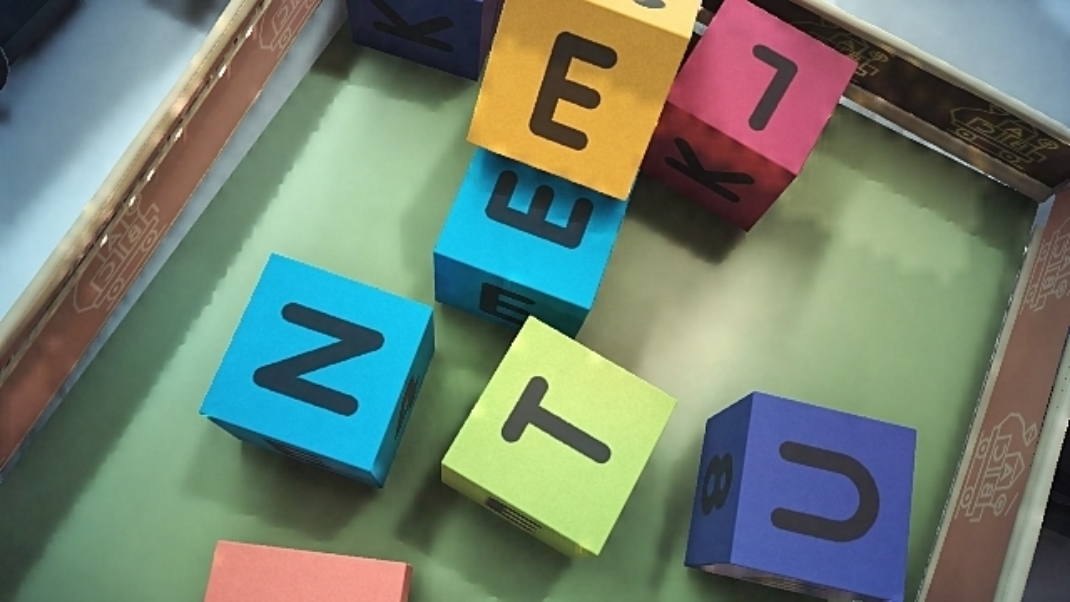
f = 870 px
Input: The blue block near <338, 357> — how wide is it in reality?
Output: A gripper closing on the blue block near <338, 357> needs an opening of about 5.8 cm.
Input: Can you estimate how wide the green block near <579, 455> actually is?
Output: Width-wise, the green block near <579, 455> comes in at 4.9 cm.
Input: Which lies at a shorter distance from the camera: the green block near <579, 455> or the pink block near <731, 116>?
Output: In this photo, of the green block near <579, 455> and the pink block near <731, 116>, the one closer to the camera is the green block.
